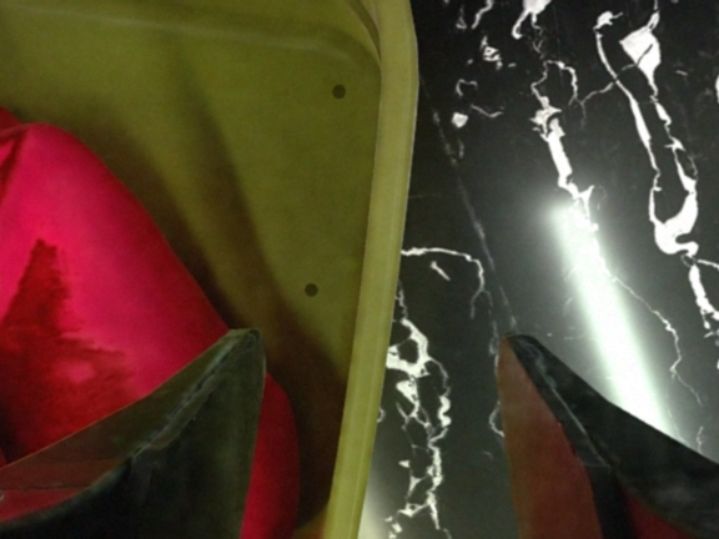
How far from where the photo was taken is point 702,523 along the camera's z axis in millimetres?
65

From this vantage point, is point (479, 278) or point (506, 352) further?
point (479, 278)

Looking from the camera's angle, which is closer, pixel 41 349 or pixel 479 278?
pixel 41 349

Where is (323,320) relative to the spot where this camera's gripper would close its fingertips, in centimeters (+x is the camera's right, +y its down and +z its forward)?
(-2.0, 1.3, 22.2)

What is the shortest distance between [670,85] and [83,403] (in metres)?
0.26

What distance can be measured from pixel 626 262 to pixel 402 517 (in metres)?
0.15

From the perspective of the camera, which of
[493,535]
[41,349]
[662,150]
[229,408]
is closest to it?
[229,408]

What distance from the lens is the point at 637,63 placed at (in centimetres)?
33.8

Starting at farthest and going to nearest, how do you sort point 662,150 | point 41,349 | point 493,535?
point 493,535, point 662,150, point 41,349

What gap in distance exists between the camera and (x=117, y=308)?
28.8 cm

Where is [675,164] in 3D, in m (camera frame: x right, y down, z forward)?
(0.131, -0.044, 0.339)

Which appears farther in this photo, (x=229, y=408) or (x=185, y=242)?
(x=185, y=242)

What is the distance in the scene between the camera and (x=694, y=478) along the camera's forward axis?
82 millimetres

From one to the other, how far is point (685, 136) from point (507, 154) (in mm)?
73

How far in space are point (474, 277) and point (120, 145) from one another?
6.61 inches

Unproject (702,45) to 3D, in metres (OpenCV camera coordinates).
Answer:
(0.140, -0.092, 0.334)

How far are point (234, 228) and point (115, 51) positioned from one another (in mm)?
94

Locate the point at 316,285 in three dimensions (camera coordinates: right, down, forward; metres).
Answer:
(-0.019, 0.007, 0.364)

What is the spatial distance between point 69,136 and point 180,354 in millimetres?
86

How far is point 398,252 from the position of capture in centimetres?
19.0

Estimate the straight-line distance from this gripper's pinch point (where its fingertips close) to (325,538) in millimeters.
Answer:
78

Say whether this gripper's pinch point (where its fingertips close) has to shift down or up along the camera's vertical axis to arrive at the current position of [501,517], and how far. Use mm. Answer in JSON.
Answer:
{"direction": "down", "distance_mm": 100}

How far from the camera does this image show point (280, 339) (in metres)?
0.37

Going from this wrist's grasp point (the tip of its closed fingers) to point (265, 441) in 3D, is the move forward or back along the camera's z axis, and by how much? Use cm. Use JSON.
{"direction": "forward", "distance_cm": 16.4}

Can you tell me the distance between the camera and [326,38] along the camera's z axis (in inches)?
13.86

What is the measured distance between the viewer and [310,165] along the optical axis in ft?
1.18

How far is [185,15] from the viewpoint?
0.36 metres
